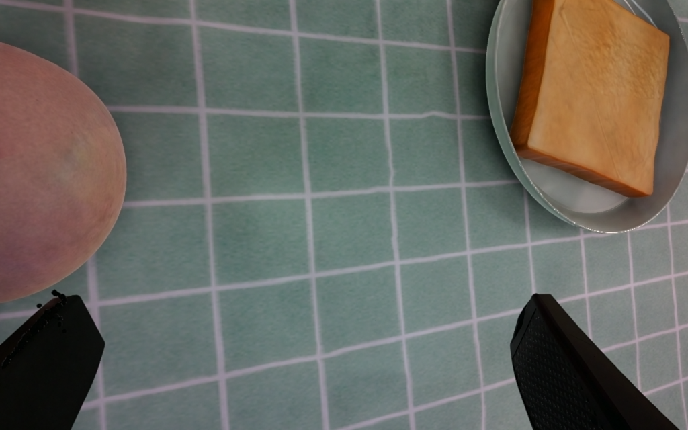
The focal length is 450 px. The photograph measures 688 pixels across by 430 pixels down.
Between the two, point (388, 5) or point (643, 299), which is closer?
point (388, 5)

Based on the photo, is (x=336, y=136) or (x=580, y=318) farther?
(x=580, y=318)

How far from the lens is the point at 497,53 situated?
25.8cm

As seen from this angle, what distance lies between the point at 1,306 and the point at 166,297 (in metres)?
0.057

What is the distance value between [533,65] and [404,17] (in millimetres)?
79

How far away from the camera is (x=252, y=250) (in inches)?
8.03

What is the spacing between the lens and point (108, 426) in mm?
178

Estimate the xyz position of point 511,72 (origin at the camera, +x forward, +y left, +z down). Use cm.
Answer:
(26.3, -9.8, -8.4)

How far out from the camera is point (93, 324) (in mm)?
106

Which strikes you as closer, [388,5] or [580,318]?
[388,5]

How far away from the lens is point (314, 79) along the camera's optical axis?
0.722 feet

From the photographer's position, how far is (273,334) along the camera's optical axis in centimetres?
20.7

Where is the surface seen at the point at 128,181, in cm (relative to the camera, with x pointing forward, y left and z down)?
(18.3, 8.8, -1.4)

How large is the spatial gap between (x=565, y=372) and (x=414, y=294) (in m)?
0.154

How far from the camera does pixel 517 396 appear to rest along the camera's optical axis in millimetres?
266

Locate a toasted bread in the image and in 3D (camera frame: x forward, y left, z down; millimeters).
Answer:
[567,115], at (258, -128, -57)

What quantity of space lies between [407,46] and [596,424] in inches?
8.21

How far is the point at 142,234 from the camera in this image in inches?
7.31
